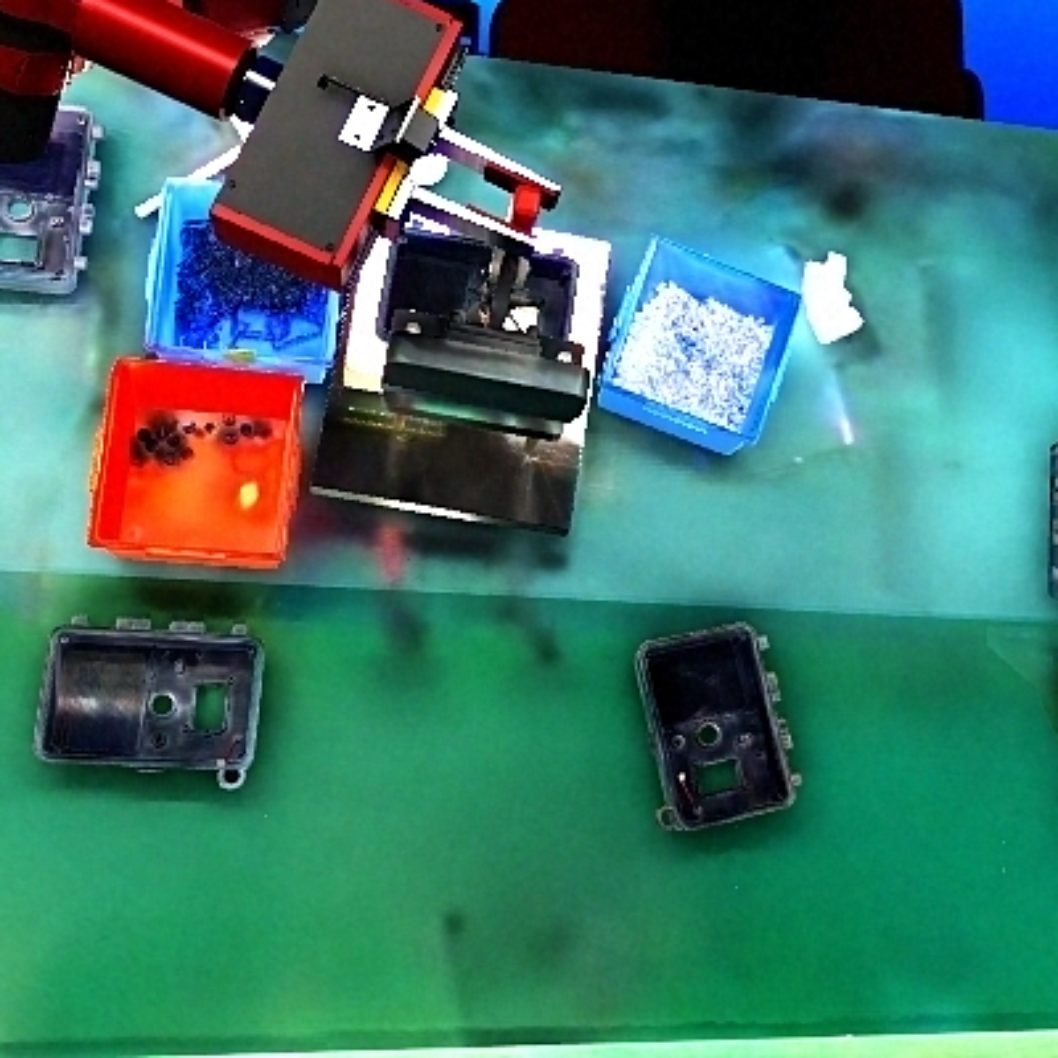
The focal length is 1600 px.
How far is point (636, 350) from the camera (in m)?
1.243
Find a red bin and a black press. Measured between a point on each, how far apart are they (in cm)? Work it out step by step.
Red bin: pixel (234, 488), depth ~ 115.2 cm
Black press: pixel (490, 413), depth ~ 109.4 cm
Offset across the image ~ 20.0 cm
Depth offset = 115.2 - 109.4 = 5.8 cm
Distance = sqrt(offset across the image**2 + depth offset**2) = sqrt(20.0**2 + 5.8**2) = 20.8 cm
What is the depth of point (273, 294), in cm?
117.9
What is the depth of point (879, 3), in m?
1.866
